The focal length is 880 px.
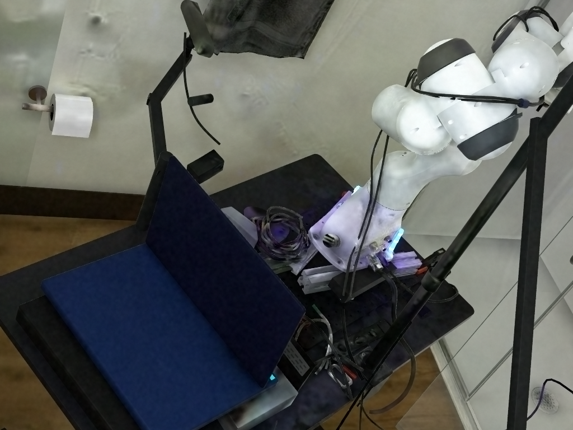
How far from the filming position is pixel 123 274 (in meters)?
1.743

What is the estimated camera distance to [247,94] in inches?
105.58

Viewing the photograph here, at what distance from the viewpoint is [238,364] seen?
169.2 centimetres

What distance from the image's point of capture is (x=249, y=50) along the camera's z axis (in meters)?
2.427

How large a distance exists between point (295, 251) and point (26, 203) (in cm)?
120.3

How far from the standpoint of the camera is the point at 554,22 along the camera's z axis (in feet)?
6.106

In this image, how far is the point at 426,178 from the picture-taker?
1.865 metres

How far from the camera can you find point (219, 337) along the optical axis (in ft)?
5.643

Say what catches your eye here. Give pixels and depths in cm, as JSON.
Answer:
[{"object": "toilet roll", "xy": [72, 122], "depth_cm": 243.1}, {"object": "open laptop computer", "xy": [181, 299], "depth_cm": 175.1}, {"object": "coil", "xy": [264, 249], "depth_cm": 192.1}]

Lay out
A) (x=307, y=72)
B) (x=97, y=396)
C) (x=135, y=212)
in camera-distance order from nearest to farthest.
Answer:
(x=97, y=396), (x=307, y=72), (x=135, y=212)

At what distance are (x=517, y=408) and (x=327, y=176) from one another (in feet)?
3.409

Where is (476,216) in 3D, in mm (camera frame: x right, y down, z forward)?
(338, 2, 1563)

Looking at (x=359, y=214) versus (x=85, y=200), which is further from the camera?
(x=85, y=200)

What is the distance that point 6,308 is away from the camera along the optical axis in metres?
1.673

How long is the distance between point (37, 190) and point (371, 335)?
129.7cm

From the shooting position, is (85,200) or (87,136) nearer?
(87,136)

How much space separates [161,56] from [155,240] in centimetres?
86.7

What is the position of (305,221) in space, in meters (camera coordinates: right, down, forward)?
(0.047, 0.016, 2.126)
